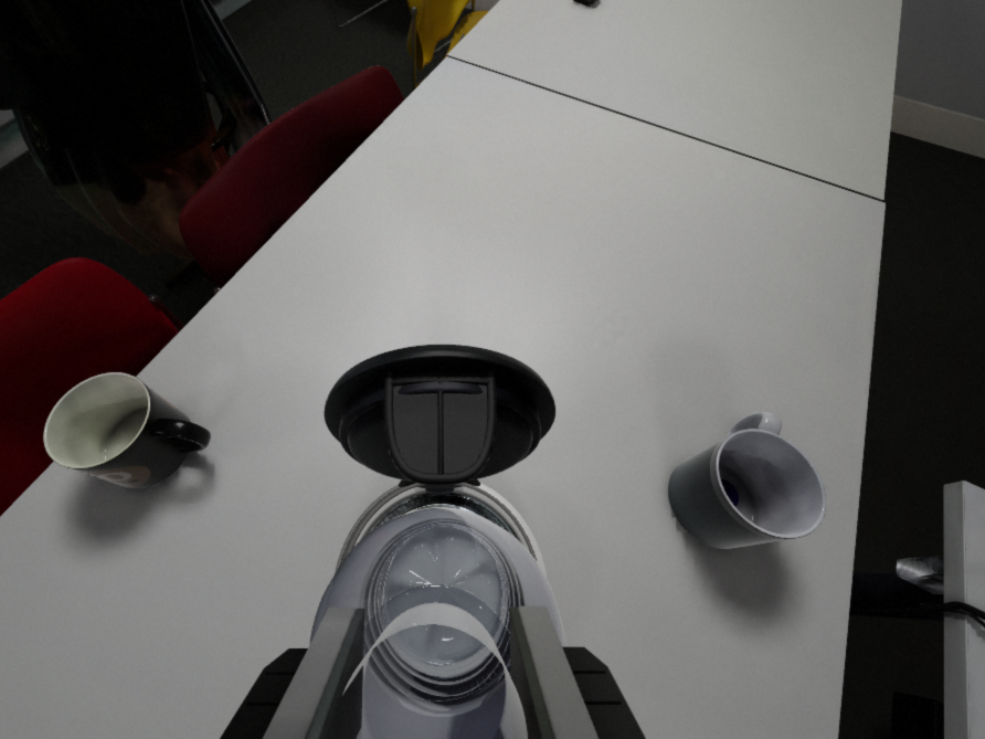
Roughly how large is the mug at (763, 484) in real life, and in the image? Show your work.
Physical size ≈ 12.5 cm
Edges: (692, 536), (805, 455)
Size in pixels = √((805 - 692)² + (536 - 455)²) = 139 px
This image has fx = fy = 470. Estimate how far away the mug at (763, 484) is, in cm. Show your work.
Distance from the camera = focal length · physical size / size in pixels = 470 · 12.5 / 139 = 42.3 cm
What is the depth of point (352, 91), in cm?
79.3
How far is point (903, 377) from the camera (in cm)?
135.7
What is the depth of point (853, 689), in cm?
98.6
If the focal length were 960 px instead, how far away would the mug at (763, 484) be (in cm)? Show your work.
Distance from the camera = focal length · physical size / size in pixels = 960 · 12.5 / 139 = 86.3 cm
